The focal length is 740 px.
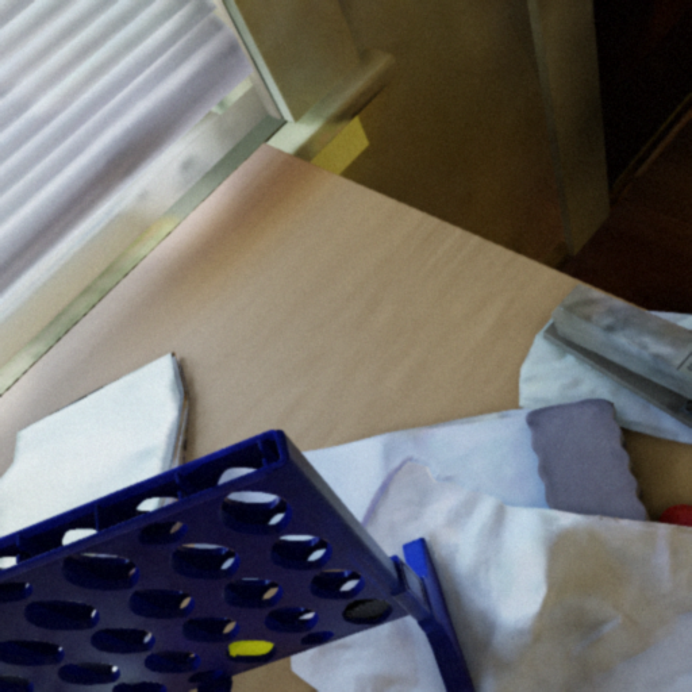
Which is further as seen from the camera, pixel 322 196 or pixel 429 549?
pixel 322 196

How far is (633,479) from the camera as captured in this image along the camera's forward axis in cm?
44.9

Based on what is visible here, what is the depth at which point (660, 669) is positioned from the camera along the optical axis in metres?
0.406

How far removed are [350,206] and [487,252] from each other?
0.152 m

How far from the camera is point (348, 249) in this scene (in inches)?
26.20

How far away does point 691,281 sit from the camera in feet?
4.496

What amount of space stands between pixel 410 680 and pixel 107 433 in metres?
0.329

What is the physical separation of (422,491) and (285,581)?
17.9 cm

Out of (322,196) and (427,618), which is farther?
(322,196)

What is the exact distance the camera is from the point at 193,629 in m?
0.398

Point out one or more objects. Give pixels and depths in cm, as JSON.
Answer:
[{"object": "purple-grey sponge", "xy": [569, 449], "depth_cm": 47.0}, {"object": "grey stapler", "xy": [588, 319], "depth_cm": 48.4}]

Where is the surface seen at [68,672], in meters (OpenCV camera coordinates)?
(-0.149, 0.175, 0.396)

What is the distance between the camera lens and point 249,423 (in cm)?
59.5

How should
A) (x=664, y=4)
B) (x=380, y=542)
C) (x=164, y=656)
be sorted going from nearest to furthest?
(x=164, y=656) < (x=380, y=542) < (x=664, y=4)

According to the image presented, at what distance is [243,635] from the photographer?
39.2cm

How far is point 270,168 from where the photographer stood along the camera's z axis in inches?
30.24

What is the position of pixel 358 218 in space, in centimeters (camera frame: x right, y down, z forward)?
(1.2, -11.8, 68.3)

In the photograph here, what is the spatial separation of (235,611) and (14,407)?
43.0 centimetres
